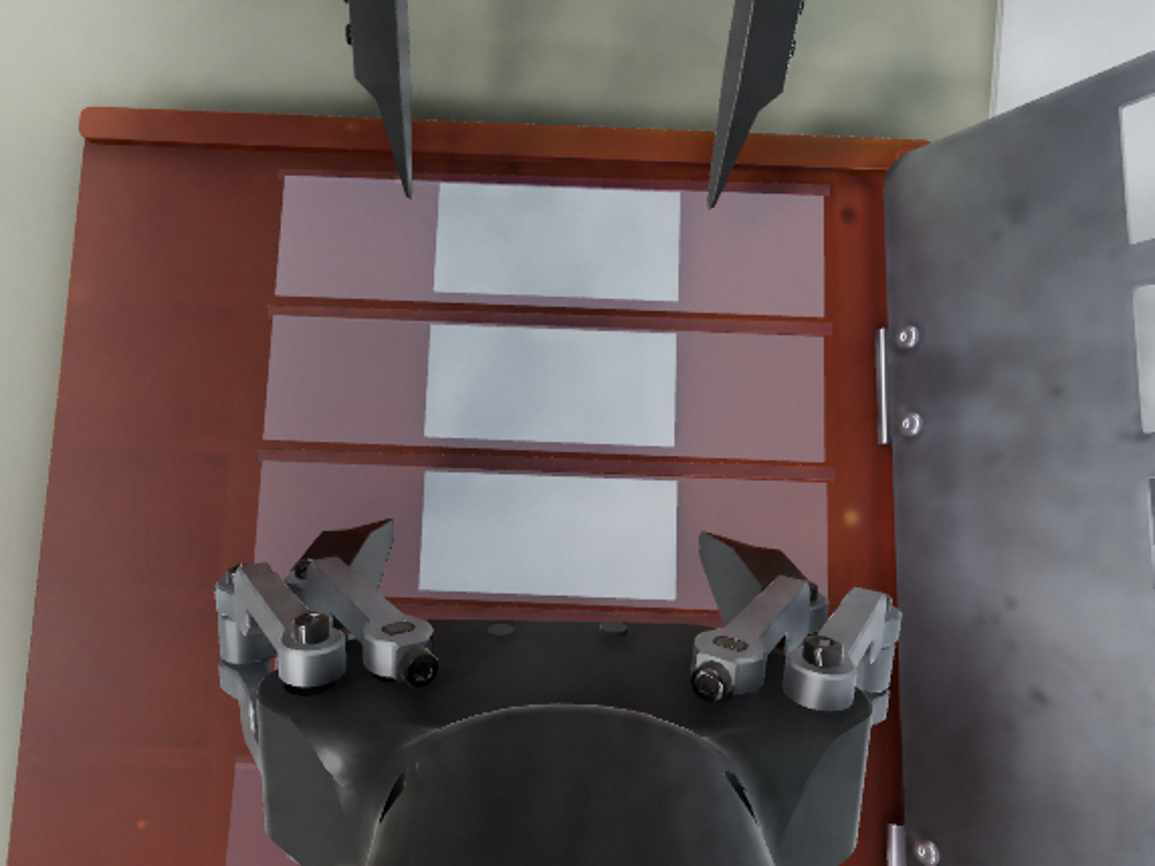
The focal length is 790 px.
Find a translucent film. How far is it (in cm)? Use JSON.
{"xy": [378, 394], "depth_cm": 24.3}
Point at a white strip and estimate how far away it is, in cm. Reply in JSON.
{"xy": [540, 247], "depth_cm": 24.7}
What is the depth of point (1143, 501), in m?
0.182
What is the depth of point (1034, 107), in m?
0.209
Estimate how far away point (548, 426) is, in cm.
24.0
